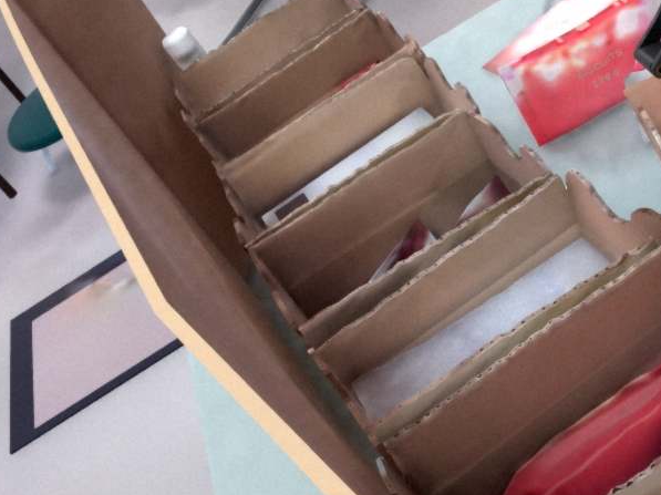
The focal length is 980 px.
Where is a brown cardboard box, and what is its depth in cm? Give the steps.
Location: (332, 68)
Edges: (196, 131), (412, 37)
Apparent span = sqrt((412 - 196)^2 + (131 - 37)^2) = 236 px
True span: about 22.9 cm
Distance from the camera = focal length * true span / apparent span = 980 * 22.9 / 236 = 95.1 cm
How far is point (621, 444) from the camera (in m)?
0.572
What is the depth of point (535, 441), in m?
0.598
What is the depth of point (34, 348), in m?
2.126
